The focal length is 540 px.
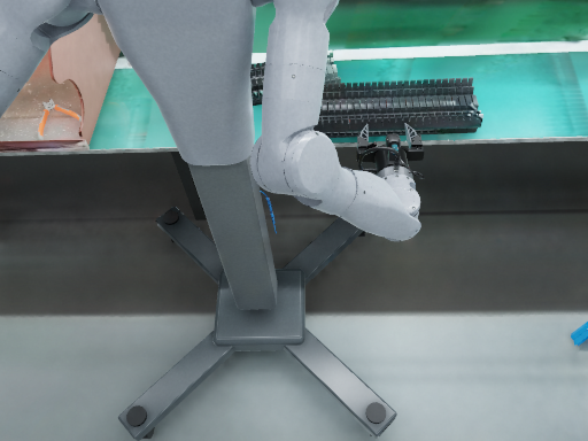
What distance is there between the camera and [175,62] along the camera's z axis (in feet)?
2.814

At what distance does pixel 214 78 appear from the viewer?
0.885 m

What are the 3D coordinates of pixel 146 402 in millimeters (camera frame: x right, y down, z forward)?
(-425, 524, 1565)

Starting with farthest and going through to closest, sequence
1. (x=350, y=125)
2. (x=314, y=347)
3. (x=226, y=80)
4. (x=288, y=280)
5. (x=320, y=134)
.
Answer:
(x=288, y=280)
(x=314, y=347)
(x=350, y=125)
(x=226, y=80)
(x=320, y=134)

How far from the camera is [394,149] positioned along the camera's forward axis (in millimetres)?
1048

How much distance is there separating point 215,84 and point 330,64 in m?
0.607

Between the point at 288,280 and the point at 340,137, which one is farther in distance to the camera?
the point at 288,280

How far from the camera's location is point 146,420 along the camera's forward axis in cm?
153.5

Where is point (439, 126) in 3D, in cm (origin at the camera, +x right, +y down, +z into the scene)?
(33.0, -21.3, 123.6)

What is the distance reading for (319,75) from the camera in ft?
2.627

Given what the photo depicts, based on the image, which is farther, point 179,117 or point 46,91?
point 46,91

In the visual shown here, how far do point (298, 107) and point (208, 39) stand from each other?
0.579ft

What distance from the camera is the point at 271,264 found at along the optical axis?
150.8 cm

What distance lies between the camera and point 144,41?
82.5 centimetres

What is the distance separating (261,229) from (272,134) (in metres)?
0.516

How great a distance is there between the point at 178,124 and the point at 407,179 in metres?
0.453

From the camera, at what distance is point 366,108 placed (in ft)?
4.151
